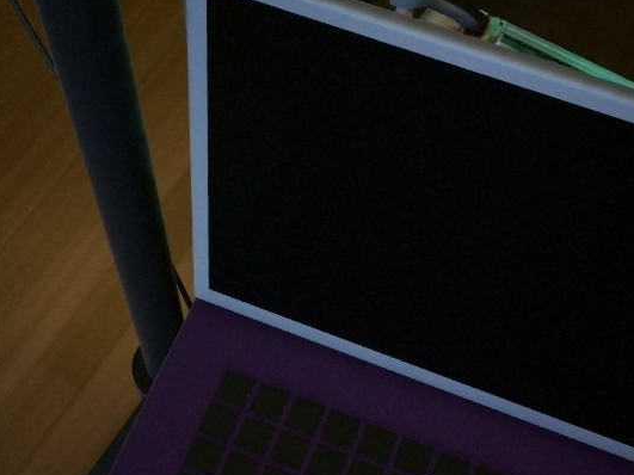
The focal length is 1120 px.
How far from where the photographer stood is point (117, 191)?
0.593m

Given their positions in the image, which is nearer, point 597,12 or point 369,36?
point 369,36

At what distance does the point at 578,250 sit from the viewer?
0.465m

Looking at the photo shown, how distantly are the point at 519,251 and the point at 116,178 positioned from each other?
219 millimetres

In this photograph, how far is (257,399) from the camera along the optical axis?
1.932 feet

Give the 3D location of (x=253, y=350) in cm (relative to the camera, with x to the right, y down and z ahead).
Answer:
(-3.4, 6.1, 60.3)

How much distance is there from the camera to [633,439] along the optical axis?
560 millimetres

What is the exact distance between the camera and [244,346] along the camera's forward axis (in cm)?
60.4

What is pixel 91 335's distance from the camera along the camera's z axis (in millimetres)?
1703

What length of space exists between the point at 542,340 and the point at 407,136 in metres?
0.134

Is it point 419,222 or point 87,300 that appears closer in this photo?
point 419,222

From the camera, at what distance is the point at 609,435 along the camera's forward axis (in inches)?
22.24

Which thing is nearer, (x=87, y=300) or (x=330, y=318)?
(x=330, y=318)

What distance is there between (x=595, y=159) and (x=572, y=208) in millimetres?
31

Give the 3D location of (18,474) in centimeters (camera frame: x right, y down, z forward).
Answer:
(-42.9, 34.0, 160.5)

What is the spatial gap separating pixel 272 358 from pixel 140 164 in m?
0.125

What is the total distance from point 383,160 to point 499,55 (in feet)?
0.267

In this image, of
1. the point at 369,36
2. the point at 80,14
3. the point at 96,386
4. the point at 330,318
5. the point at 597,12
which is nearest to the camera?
the point at 369,36

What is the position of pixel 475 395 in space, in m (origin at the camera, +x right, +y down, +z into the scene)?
(0.083, 0.082, 0.584)

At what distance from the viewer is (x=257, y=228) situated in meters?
0.540

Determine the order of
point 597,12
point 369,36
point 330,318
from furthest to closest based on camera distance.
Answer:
1. point 597,12
2. point 330,318
3. point 369,36

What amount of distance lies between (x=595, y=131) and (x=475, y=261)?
0.104 m

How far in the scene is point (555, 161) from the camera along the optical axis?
1.413 ft
